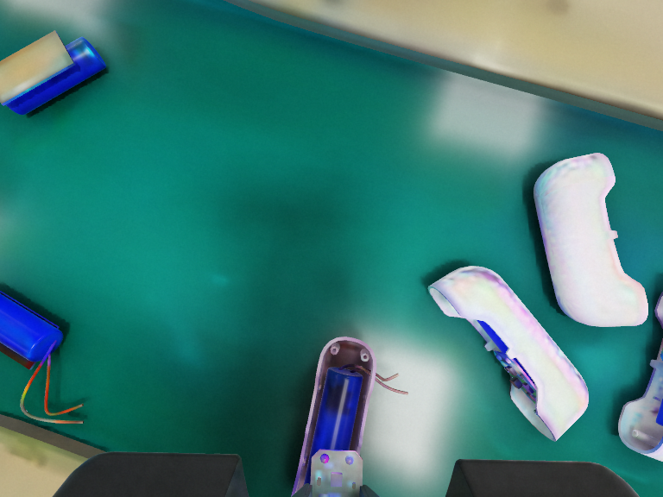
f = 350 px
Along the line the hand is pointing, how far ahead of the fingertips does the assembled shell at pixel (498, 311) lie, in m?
Roughly 0.051 metres.
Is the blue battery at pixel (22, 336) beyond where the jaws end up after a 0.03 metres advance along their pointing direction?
Yes.
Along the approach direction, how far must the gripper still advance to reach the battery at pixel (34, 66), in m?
Roughly 0.118 metres.
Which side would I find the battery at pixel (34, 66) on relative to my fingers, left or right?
Left.
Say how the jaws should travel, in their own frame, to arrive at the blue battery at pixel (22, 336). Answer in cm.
Left 15.9 centimetres; up 3.6 centimetres; forward 5.3 centimetres.
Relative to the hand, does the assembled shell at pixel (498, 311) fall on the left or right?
Right.
